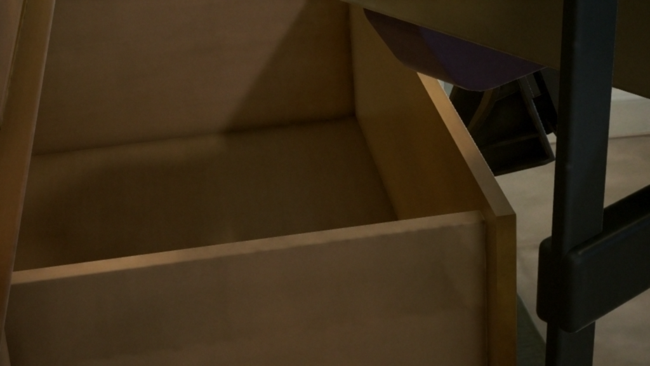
[request] Tell me the distance from the viewpoint to the spot at pixel (526, 254).
A. 1735 mm
B. 1023 mm
C. 356 mm
D. 603 mm
[reply] A
[request] I'd like to know which is nearer the camera: the spot at pixel (362, 229) or the spot at pixel (163, 215).
A. the spot at pixel (163, 215)
B. the spot at pixel (362, 229)
[reply] B
[request] The spot at pixel (62, 235) or the spot at pixel (214, 341): which one is nearer the camera?
A. the spot at pixel (62, 235)
B. the spot at pixel (214, 341)
[reply] B
[request] In three-dimensional space, how far apart are the spot at pixel (534, 124) and the spot at pixel (62, 235)?
A. 255 mm
B. 377 mm
C. 172 mm
D. 116 mm
[reply] B
[request] I want to know how far the spot at pixel (401, 171) is from the camera.
A. 459 mm
B. 942 mm
[reply] B
[request] How far away does the spot at pixel (534, 124) sit from the point where this was shot?
A. 1468 mm
B. 540 mm
C. 891 mm
[reply] C
[request] Estimate the distance that separates the spot at pixel (163, 215) and the spot at pixel (214, 341).
A. 348 mm
B. 842 mm
C. 541 mm
[reply] A
